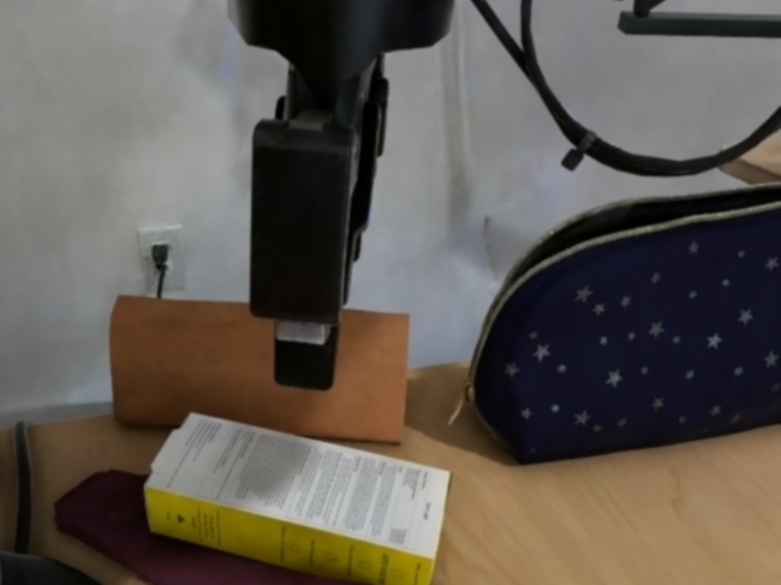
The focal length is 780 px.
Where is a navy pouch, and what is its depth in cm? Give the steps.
Position in the image: (690, 290)
Opposite edges: (604, 205), (630, 450)
Size in pixels = sqrt((630 - 604)^2 + (450 - 205)^2) = 246 px
Actual size ≈ 13.3 cm
Depth = focal length * actual size / size in pixels = 780 * 13.3 / 246 = 42.2 cm
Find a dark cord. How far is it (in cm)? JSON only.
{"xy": [22, 547], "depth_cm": 34.2}
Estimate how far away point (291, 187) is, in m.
0.214
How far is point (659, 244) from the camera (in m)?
0.376
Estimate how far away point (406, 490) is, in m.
0.351
